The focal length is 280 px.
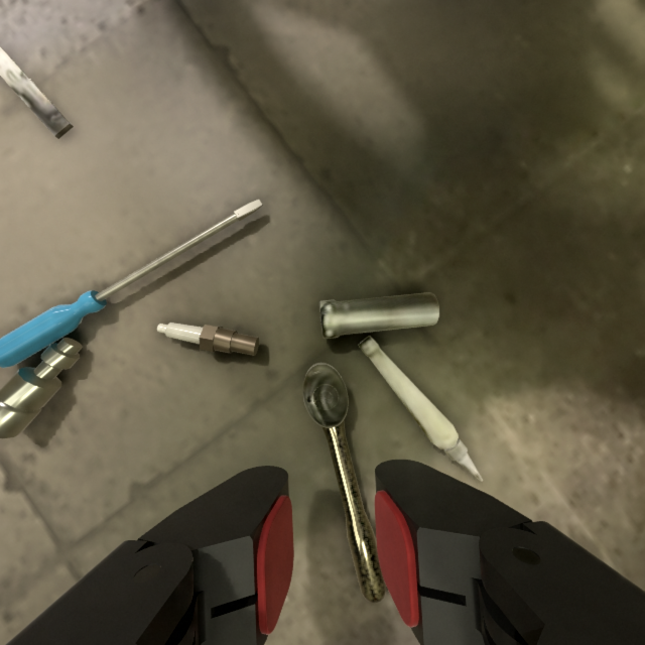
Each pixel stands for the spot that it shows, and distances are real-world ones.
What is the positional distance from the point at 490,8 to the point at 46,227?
377 mm

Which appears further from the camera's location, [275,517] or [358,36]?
[358,36]

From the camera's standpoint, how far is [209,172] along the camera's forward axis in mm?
212

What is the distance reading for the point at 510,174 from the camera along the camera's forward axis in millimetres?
213

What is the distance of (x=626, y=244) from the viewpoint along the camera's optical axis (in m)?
0.211

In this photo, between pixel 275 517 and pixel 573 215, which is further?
pixel 573 215

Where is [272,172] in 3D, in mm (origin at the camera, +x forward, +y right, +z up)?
(212, -37, 112)

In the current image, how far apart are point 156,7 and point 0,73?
4.91 inches

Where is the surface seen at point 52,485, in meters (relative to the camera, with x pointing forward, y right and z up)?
(0.199, -0.190, -0.115)

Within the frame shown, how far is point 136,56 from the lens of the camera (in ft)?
0.710

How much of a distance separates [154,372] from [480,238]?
25.8 centimetres

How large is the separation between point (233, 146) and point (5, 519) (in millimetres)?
312

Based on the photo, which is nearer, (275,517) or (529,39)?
(275,517)

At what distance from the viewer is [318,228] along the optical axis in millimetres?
210

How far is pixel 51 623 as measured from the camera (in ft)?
0.198

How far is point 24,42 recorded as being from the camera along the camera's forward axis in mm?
216

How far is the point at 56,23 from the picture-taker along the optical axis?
217 mm
